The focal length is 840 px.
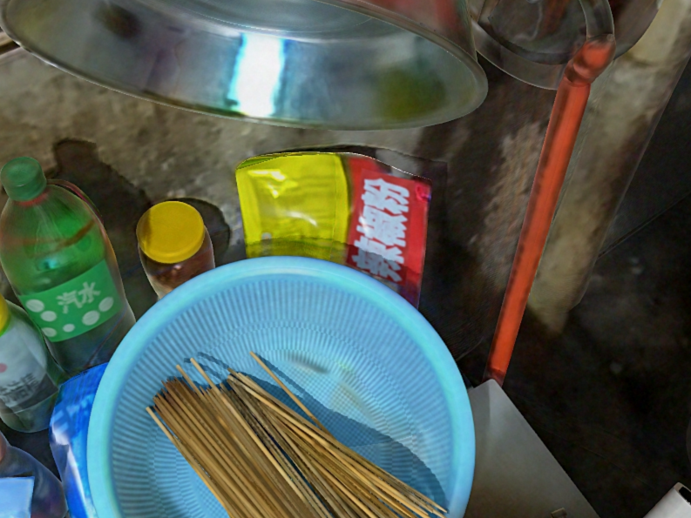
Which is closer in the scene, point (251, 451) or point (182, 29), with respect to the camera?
point (182, 29)

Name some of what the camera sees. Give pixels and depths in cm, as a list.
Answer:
- red handled long utensil (565, 99): 62.2 cm

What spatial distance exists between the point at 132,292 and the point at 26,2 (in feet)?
1.52

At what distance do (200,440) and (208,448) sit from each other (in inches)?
0.84

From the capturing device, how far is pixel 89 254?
0.73 metres

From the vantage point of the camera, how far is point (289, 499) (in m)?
0.75

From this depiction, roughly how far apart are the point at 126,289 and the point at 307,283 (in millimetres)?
276

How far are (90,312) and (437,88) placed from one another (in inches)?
14.82

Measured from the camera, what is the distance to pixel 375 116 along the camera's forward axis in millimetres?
746

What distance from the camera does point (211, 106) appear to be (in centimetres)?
77.4

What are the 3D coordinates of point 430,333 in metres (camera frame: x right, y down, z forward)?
(0.079, 0.069, 0.792)

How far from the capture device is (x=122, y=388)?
77.3 cm

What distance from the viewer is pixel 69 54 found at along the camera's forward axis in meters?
0.67

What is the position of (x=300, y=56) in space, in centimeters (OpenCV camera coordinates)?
(-4.1, -18.2, 75.6)

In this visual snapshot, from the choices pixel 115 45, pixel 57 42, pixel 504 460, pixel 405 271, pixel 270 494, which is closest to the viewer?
pixel 57 42

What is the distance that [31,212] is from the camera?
0.68m

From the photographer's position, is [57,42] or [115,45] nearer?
[57,42]

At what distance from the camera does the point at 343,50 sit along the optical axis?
2.425ft
